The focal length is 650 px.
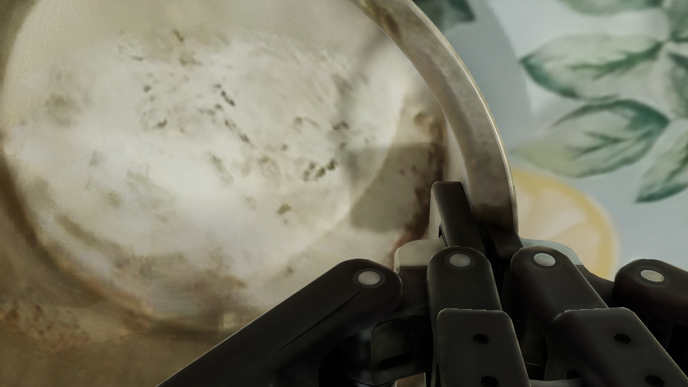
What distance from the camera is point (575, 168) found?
20.1 centimetres

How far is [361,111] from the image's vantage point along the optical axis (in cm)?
18.8

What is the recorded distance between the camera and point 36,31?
0.179m

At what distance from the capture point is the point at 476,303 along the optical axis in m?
0.113

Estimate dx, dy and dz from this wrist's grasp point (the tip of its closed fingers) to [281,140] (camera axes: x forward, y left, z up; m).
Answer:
(0.021, 0.049, 0.022)

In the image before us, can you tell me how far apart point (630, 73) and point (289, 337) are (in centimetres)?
13.4

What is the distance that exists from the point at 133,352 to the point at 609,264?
0.531 feet

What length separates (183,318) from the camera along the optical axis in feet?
0.752

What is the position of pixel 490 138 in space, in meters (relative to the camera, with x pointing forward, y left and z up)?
(0.132, -0.030, 0.011)

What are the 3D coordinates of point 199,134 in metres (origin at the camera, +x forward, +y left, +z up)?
(0.193, 0.043, 0.018)

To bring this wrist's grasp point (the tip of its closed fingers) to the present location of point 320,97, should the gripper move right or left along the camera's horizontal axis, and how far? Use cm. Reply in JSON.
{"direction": "left", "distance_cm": 3.7}

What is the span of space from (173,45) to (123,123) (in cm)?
3.0

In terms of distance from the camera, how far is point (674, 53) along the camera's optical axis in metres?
0.182

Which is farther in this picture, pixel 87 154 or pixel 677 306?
pixel 87 154

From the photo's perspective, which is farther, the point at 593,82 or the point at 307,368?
the point at 593,82

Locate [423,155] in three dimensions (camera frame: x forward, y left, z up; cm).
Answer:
(19.4, -2.4, 1.1)

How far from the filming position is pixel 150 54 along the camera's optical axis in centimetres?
18.1

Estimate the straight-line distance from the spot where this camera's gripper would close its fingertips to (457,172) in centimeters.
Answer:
1.1

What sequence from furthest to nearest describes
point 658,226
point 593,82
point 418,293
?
1. point 658,226
2. point 593,82
3. point 418,293

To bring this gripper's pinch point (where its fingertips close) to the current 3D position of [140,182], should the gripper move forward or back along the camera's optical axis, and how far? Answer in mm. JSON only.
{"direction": "forward", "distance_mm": 30}

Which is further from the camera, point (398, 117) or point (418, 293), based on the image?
point (398, 117)

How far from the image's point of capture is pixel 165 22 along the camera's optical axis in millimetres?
177

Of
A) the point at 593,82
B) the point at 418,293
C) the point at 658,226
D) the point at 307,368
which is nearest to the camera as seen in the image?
the point at 307,368

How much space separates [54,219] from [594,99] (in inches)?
6.76

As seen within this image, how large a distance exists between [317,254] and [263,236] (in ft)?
0.062

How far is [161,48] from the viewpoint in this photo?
180 mm

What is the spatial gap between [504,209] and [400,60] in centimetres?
6.0
